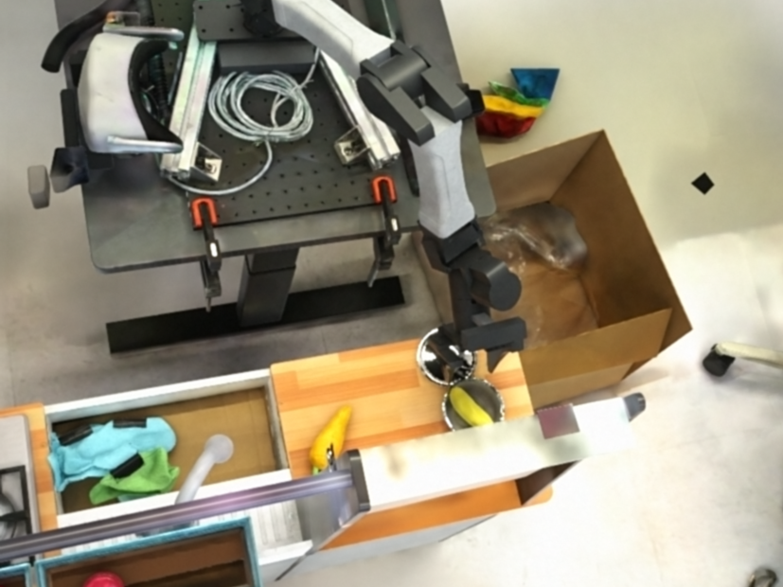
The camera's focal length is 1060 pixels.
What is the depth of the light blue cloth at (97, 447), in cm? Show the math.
True size ≈ 18.5 cm
Edge pixels: (50, 464), (166, 423)
Size in the image = √((166 - 50)² + (464 - 423)²) = 123 px
Depth = focal length × true size / size in the image = 1060 × 18.5 / 123 = 159.4 cm
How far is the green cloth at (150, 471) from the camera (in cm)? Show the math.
True size ≈ 10.5 cm
Edge pixels: (102, 479), (178, 467)
Size in the image = √((178 - 102)² + (479 - 467)²) = 77 px
Depth = focal length × true size / size in the image = 1060 × 10.5 / 77 = 144.5 cm
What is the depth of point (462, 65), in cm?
257.4
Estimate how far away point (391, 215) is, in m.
1.558
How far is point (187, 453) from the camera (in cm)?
162.6
